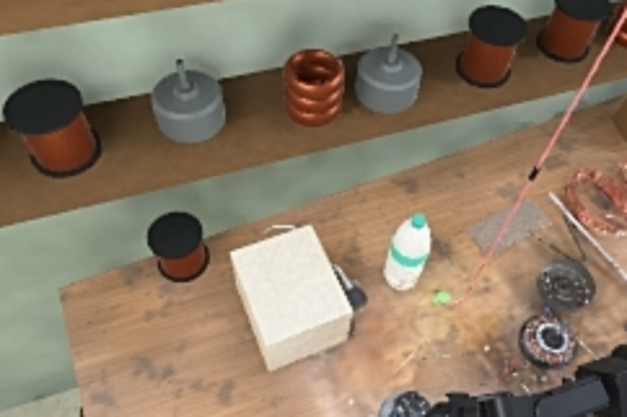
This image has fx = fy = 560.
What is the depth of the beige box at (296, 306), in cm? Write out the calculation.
Actual size ~ 28.0 cm
Endpoints: (271, 238), (314, 352)
Size in pixels = sqrt((314 - 271)**2 + (352 - 238)**2) = 122 px
Depth = focal length * actual size / size in pixels = 560 * 28.0 / 122 = 128.5 cm
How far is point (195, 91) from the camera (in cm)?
109.2
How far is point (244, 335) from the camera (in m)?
1.34
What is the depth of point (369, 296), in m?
1.43
